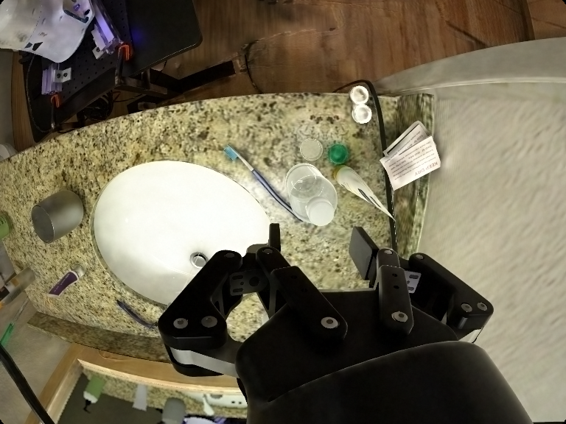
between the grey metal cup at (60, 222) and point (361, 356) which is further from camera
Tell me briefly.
The more distant is the grey metal cup at (60, 222).
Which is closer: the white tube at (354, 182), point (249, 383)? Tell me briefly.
The nearer one is point (249, 383).
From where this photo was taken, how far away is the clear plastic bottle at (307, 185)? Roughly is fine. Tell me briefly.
That's 28 centimetres.
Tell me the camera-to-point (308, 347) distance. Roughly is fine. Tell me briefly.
The depth is 7 centimetres.
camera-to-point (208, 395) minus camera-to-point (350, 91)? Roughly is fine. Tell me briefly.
The gap is 6 centimetres.
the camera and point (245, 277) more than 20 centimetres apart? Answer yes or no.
No
